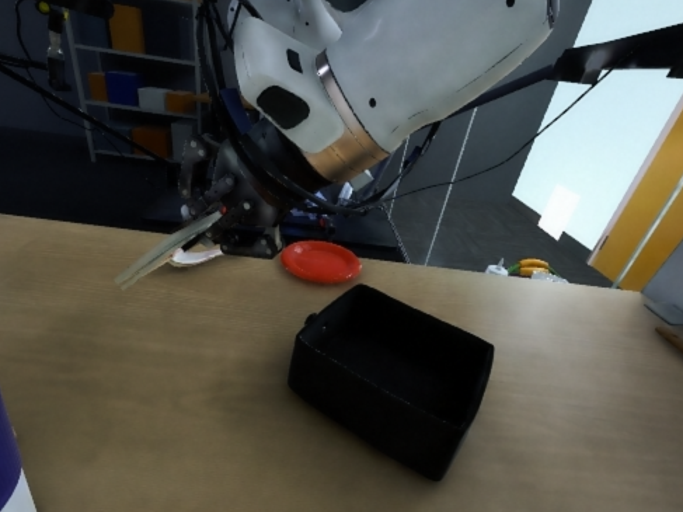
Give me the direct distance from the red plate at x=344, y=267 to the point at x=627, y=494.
42.0 centimeters.
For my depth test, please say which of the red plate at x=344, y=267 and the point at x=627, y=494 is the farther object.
The red plate at x=344, y=267.
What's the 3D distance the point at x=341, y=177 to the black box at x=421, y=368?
25.0 centimeters.
